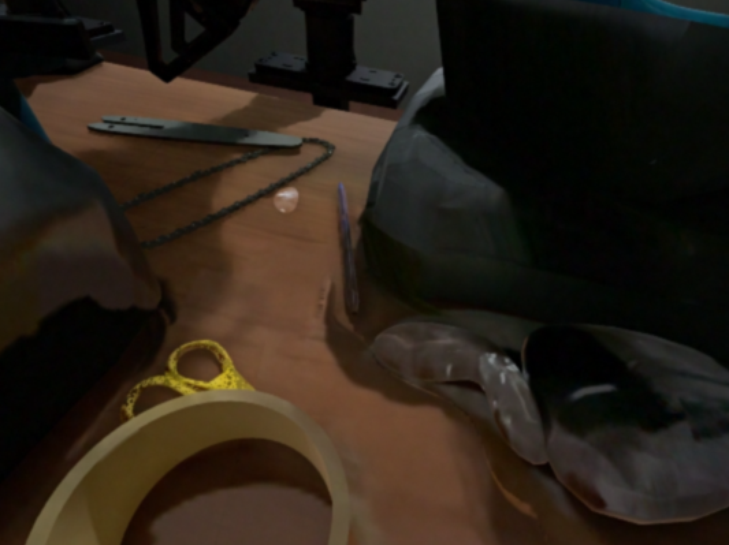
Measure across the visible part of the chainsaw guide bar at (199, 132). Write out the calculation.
Actual size: about 19.7 cm
Endpoints: (94, 122), (302, 143)
Size in the image = sqrt((302 - 94)^2 + (143 - 122)^2) = 209 px
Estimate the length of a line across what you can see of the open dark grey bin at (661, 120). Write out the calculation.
Actual size: about 8.1 cm
Endpoints: (647, 202), (679, 18)
Size in the image = sqrt((679 - 647)^2 + (202 - 18)^2) = 187 px
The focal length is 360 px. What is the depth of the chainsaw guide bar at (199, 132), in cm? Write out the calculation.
Depth = focal length * actual size / size in the image = 360 * 19.7 / 209 = 33.9 cm
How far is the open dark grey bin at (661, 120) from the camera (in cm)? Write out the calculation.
Depth = focal length * actual size / size in the image = 360 * 8.1 / 187 = 15.6 cm
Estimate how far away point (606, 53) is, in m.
0.156
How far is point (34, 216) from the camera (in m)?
0.117
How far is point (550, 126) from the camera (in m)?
0.202
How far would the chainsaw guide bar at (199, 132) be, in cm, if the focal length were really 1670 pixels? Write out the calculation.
Depth = focal length * actual size / size in the image = 1670 * 19.7 / 209 = 157.4 cm
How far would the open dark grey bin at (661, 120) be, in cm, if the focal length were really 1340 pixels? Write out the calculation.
Depth = focal length * actual size / size in the image = 1340 * 8.1 / 187 = 58.0 cm
